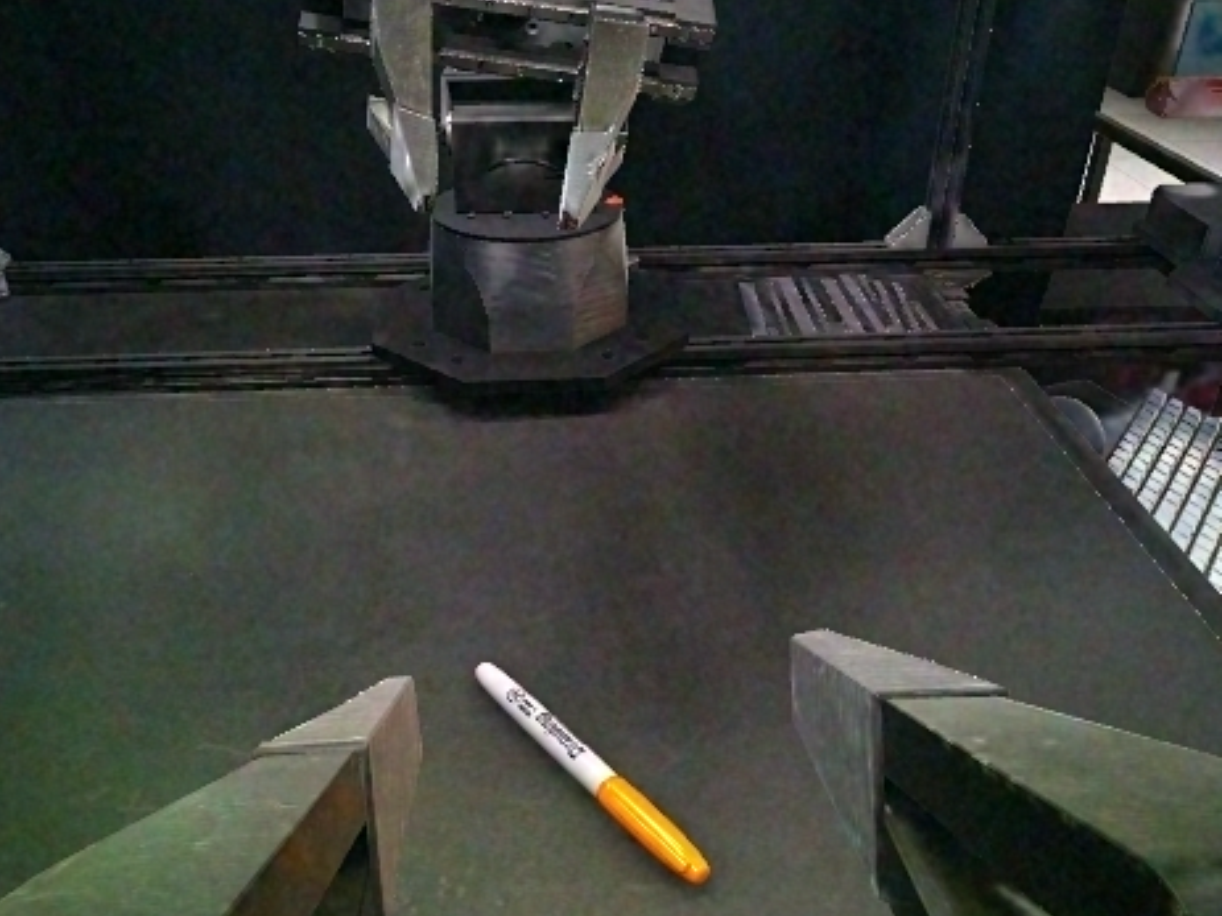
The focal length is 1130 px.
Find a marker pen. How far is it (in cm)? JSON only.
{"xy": [531, 716], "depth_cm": 45.8}
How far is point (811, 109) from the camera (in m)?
0.862
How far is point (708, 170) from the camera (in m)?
0.903
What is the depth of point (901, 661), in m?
0.130
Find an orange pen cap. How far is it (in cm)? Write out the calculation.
Location: (613, 795)
Opposite edges: (607, 785), (703, 881)
Size in the image = sqrt((703 - 607)**2 + (881 - 785)**2) = 136 px
Real size ~ 5.0 cm
Depth = focal length * real size / size in the image = 1130 * 5.0 / 136 = 41.5 cm
